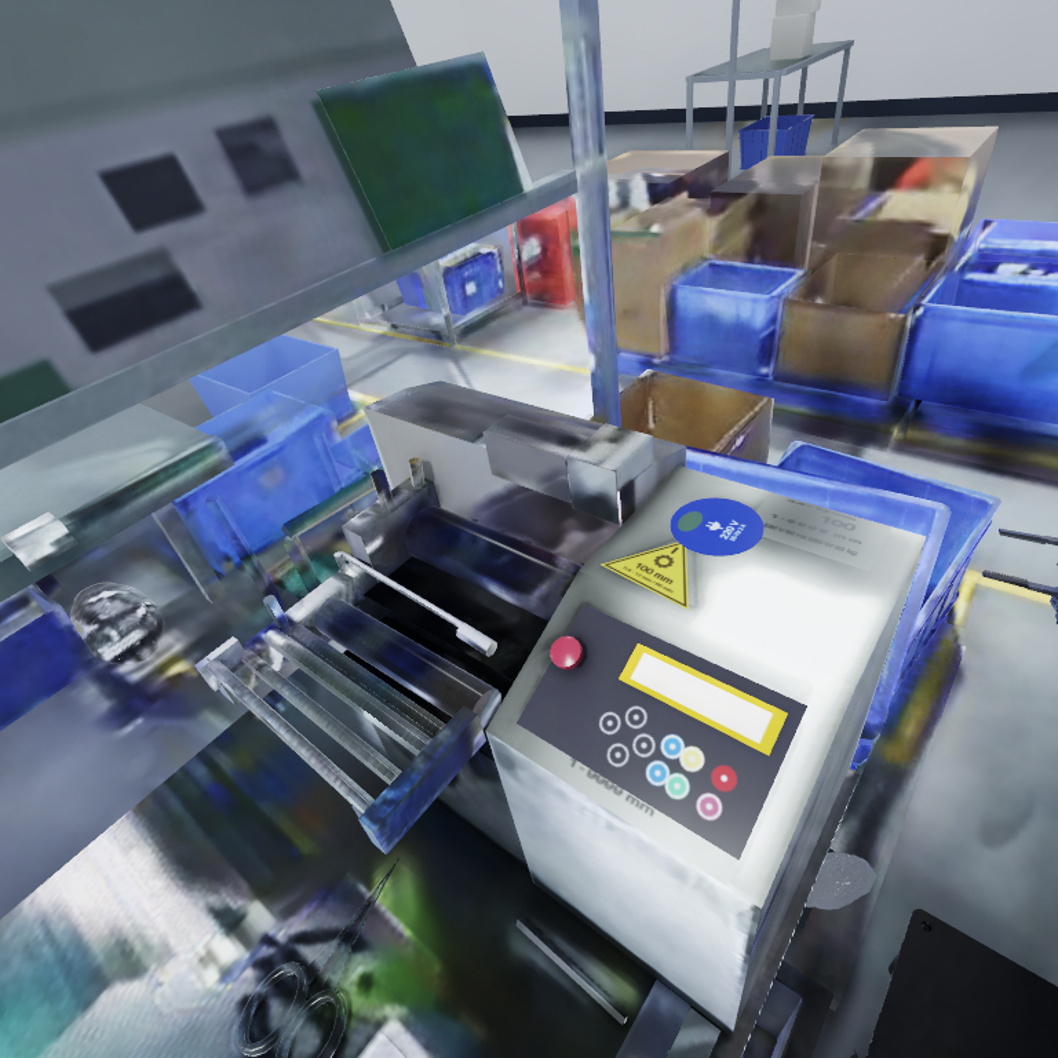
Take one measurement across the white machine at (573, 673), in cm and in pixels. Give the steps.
True span ~ 43.7 cm
Opposite edges: (338, 571), (838, 790)
Span in pixels = sqrt((838 - 338)**2 + (790 - 571)**2) = 546 px
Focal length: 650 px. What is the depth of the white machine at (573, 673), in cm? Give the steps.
Depth = focal length * true span / span in pixels = 650 * 43.7 / 546 = 52.0 cm
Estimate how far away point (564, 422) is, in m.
0.598
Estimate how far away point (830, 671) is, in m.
0.377
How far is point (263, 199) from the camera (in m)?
0.621
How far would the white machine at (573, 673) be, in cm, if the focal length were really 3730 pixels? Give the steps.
Depth = focal length * true span / span in pixels = 3730 * 43.7 / 546 = 298.5 cm
